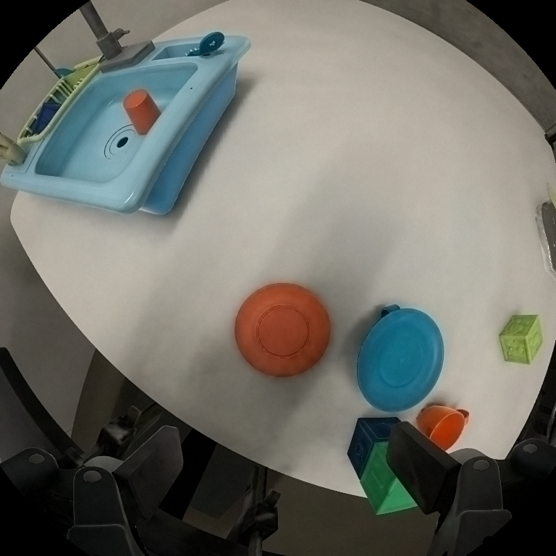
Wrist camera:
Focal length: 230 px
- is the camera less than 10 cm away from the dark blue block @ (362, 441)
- No
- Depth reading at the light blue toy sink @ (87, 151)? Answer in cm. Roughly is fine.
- 21 cm
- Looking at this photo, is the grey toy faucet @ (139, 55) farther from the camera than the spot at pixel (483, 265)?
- No
